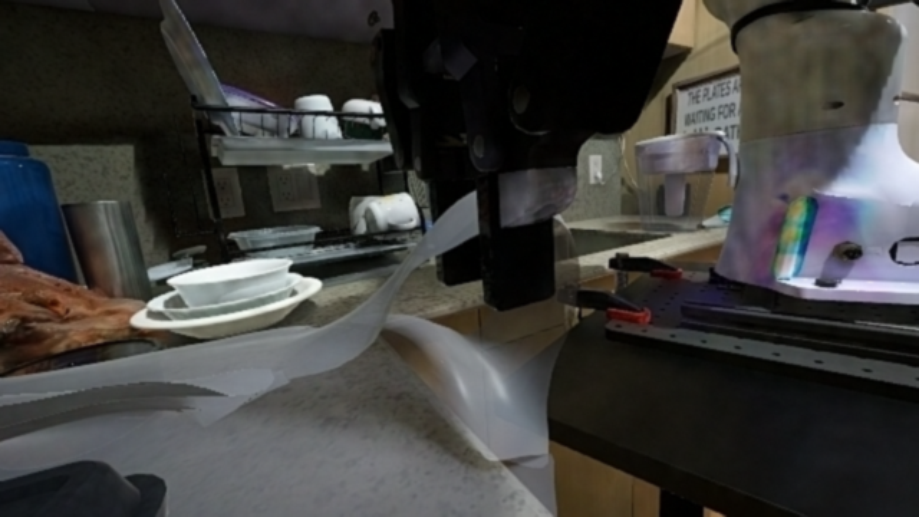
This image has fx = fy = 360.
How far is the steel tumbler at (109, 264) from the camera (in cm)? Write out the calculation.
Physical size ~ 14.4 cm
Endpoints: (95, 202), (118, 298)
Size in the image = sqrt((118 - 95)**2 + (298 - 202)**2) = 99 px
Distance from the camera = focal length * physical size / size in the image = 360 * 14.4 / 99 = 52.4 cm
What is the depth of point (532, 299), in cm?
10.4
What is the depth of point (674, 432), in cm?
23.5
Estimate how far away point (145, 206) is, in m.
0.805
